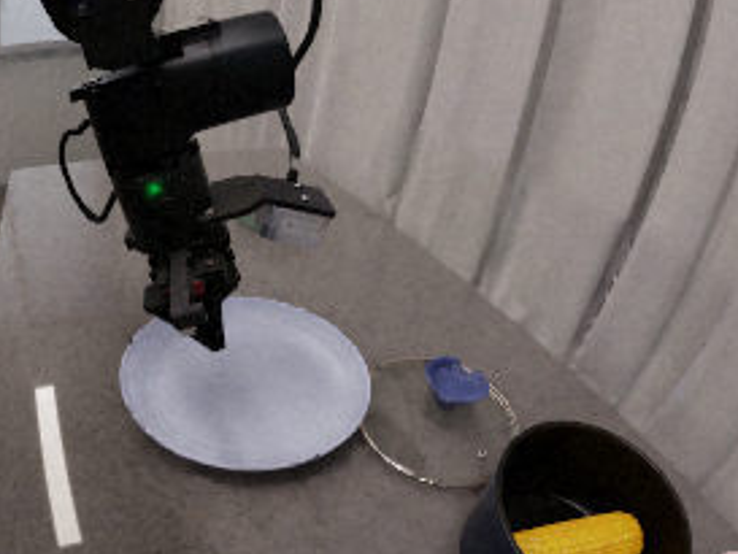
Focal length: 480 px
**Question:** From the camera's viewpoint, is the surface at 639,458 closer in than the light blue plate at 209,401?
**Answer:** yes

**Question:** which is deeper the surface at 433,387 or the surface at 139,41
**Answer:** the surface at 433,387

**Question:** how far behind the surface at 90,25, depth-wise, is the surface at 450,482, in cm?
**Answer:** approximately 20.0 centimeters

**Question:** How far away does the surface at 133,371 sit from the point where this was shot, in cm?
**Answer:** approximately 38.7 centimeters

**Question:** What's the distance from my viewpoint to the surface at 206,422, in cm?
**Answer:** approximately 37.2 centimeters

